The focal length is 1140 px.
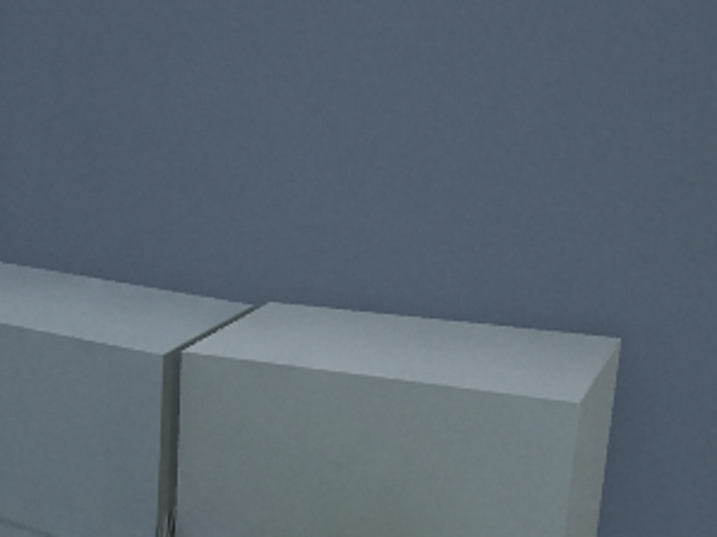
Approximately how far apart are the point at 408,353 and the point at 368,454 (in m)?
0.076

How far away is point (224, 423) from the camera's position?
783mm

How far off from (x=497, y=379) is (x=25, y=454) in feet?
1.222

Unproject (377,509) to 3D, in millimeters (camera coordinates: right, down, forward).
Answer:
(13, 160, 752)

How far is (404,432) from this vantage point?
732mm

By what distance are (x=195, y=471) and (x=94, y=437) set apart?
82mm

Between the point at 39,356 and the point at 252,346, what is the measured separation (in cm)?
16.5

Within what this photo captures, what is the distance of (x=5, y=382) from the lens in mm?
841

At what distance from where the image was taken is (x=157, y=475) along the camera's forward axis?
80.6 centimetres

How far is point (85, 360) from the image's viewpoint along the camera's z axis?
0.808 metres

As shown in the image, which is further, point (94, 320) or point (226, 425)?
point (94, 320)

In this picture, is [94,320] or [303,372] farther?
[94,320]

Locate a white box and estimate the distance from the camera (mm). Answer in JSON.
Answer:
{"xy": [425, 499], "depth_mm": 737}

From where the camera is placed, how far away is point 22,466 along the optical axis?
2.800 feet

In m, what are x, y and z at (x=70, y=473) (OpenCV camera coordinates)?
(-0.216, 0.155, 0.836)

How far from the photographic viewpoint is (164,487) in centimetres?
81.7

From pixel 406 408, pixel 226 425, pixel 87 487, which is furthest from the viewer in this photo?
pixel 87 487

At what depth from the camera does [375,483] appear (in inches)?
29.45
